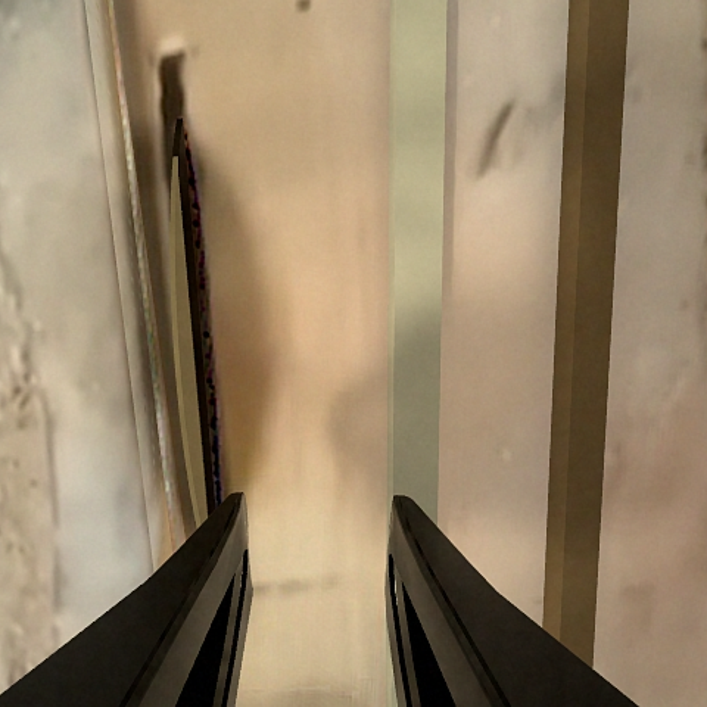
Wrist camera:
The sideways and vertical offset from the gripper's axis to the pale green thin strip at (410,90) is 2.6 centimetres to the right and 9.4 centimetres up.
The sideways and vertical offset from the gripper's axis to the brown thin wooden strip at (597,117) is 7.9 centimetres to the right and 8.7 centimetres up.
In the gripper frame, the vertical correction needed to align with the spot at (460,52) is 10.6 centimetres up.
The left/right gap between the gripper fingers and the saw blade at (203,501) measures 3.4 centimetres to the left.
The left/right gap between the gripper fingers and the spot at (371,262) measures 1.7 centimetres to the right.
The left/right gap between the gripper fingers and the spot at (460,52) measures 4.3 centimetres to the right.
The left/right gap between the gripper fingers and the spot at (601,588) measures 9.8 centimetres to the right.
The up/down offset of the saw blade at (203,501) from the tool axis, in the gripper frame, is 1.9 centimetres down.
